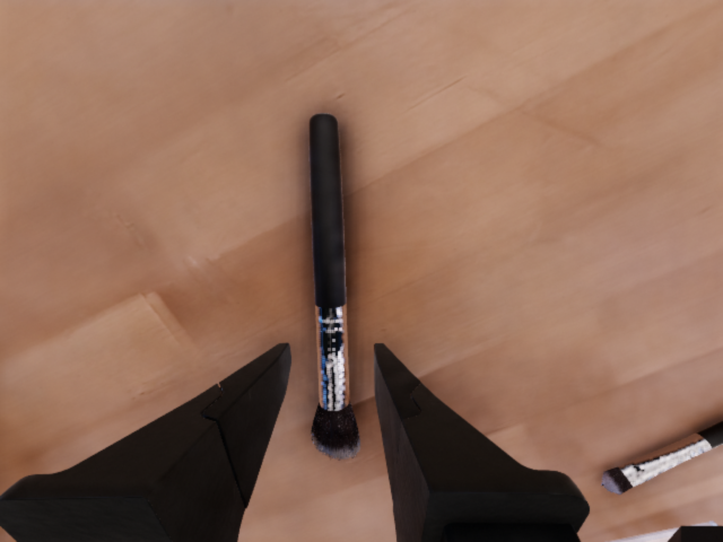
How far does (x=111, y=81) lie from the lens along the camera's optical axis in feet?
0.37

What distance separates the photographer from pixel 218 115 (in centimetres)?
11.7

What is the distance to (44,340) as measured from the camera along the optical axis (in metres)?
0.14

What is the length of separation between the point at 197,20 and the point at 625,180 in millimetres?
171

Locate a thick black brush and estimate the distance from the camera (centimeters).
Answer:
(329, 437), 13.4 centimeters

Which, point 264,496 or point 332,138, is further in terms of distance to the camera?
point 264,496

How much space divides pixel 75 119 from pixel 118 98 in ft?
0.06

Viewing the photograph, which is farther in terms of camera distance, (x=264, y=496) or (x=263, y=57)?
(x=264, y=496)

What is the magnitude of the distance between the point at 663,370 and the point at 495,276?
3.89 inches

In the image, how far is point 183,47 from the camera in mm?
110

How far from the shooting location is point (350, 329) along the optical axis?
142mm

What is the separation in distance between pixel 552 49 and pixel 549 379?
0.14 meters

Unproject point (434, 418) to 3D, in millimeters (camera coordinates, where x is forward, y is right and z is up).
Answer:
(73, 17, -35)

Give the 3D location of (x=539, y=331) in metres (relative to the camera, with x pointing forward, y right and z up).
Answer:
(0.143, 0.082, -0.028)

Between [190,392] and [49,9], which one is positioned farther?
[190,392]

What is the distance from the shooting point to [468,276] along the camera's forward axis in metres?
0.14

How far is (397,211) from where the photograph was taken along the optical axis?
12.7cm

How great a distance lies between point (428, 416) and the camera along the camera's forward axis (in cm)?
7.4
